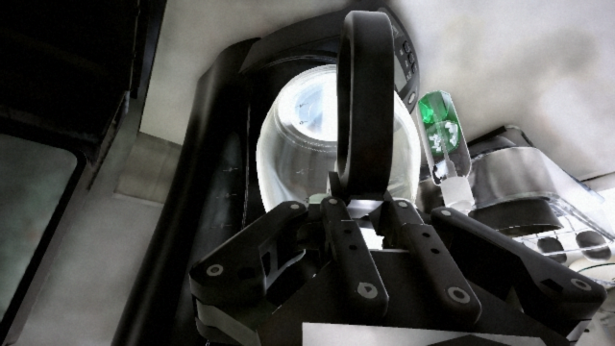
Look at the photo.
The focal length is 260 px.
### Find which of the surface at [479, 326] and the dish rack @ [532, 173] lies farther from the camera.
the dish rack @ [532, 173]

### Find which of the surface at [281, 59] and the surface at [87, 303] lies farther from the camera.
the surface at [87, 303]

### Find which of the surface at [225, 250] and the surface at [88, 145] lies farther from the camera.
the surface at [88, 145]

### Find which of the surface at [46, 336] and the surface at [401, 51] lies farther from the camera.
the surface at [46, 336]

